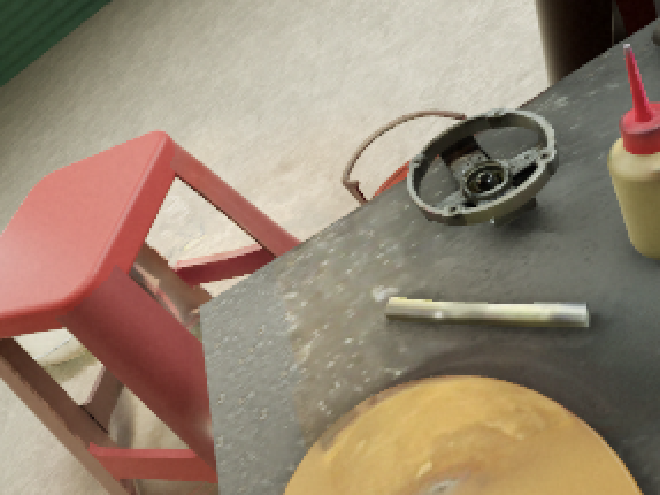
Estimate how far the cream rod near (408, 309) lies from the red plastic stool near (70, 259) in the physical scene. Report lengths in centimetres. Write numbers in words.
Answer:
Forty-seven centimetres.
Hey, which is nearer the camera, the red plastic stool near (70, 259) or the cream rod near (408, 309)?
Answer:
The cream rod.
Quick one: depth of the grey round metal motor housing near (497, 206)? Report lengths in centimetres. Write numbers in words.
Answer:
Forty-three centimetres.
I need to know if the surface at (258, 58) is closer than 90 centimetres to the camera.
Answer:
No.
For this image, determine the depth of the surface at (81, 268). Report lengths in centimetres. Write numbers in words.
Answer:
Sixty-nine centimetres.
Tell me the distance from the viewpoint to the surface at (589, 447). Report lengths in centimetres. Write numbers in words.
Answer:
Thirty-two centimetres.
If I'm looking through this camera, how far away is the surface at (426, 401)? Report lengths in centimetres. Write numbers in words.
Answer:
Thirty-eight centimetres.
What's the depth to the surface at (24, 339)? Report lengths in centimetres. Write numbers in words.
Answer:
One hundred forty-five centimetres.
